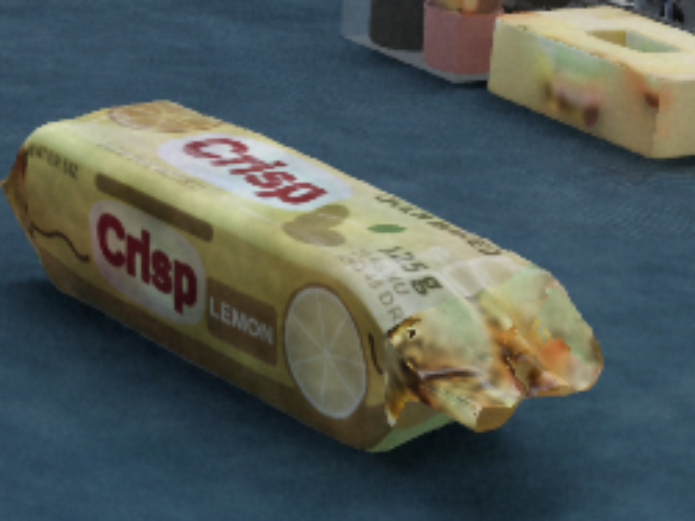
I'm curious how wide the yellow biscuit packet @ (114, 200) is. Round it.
roughly 7 centimeters
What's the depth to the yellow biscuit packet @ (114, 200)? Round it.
roughly 60 centimeters
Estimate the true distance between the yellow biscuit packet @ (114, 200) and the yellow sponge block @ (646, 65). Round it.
roughly 31 centimeters
